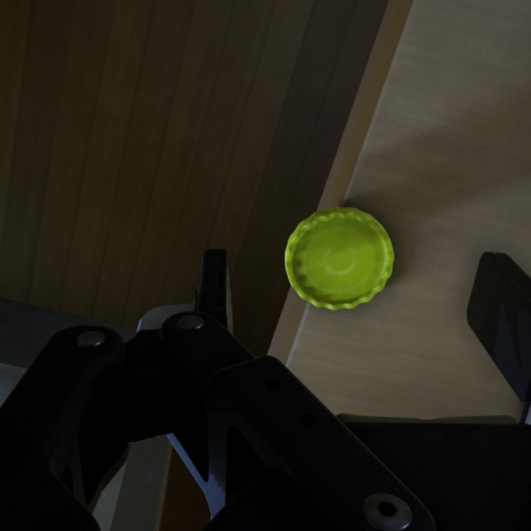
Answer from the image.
Counting only the direction the gripper points, the yellow disc @ (335, 266) is ahead of the jaw tips by 1.2 cm.
Counting only the direction the gripper points, the spot at (368, 366) is ahead of the jaw tips by 1.6 cm.
Counting only the direction the gripper points, the spot at (443, 33) is ahead of the jaw tips by 1.5 cm.
Counting only the direction the gripper points, the spot at (409, 83) is ahead of the jaw tips by 1.5 cm.
The gripper is lined up with the spot at (368, 366) once it moves 1.3 cm to the right and 4.3 cm down.
